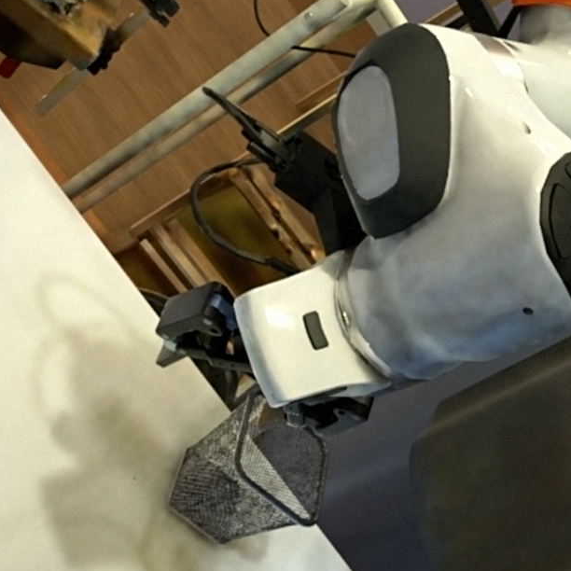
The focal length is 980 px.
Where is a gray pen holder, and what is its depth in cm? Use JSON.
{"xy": [194, 504], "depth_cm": 88.6}
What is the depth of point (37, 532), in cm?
75.8
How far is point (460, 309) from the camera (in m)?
0.462
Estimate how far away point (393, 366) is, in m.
0.517
